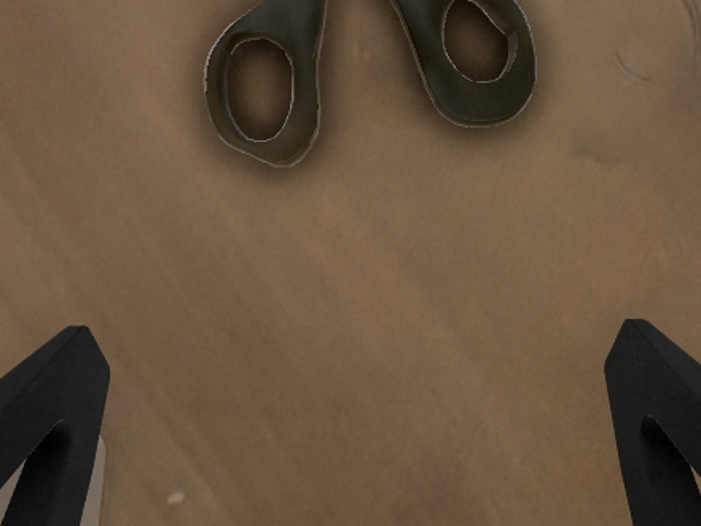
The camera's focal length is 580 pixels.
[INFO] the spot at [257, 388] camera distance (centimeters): 16.4
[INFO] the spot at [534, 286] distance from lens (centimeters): 16.0
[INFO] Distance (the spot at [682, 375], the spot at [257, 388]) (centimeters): 11.4
